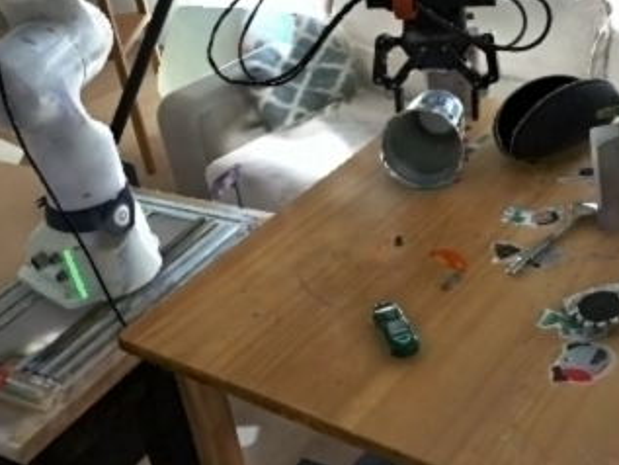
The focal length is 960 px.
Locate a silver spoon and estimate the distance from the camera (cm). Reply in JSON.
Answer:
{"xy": [592, 204], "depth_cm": 98.2}

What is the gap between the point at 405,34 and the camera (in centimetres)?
113.4

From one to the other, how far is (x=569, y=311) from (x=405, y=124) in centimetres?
40.0

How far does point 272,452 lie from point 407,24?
125.0cm

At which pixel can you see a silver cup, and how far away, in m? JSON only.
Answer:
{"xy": [432, 122], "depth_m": 1.188}

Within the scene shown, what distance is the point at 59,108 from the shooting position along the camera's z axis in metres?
1.215

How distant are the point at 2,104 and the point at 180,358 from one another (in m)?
0.449

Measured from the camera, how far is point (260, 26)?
294.0 cm

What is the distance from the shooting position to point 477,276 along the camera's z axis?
933mm

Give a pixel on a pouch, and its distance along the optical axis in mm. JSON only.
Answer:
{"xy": [618, 159], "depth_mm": 927}

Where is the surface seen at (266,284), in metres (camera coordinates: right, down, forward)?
(-0.043, 0.052, 0.982)

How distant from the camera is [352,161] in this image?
1184 millimetres

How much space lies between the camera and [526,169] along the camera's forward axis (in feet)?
3.599

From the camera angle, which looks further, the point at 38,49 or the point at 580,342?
the point at 38,49

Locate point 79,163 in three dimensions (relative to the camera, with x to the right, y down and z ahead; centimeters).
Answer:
(-30.3, -9.2, 128.8)

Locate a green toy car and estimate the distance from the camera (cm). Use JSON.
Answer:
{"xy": [393, 327], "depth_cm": 85.9}

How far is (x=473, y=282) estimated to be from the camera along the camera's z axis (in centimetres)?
92.5

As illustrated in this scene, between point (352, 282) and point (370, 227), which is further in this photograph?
point (370, 227)

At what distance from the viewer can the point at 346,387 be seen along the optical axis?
826 mm

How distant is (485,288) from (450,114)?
255 millimetres

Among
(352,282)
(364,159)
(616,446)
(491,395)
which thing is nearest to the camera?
(616,446)
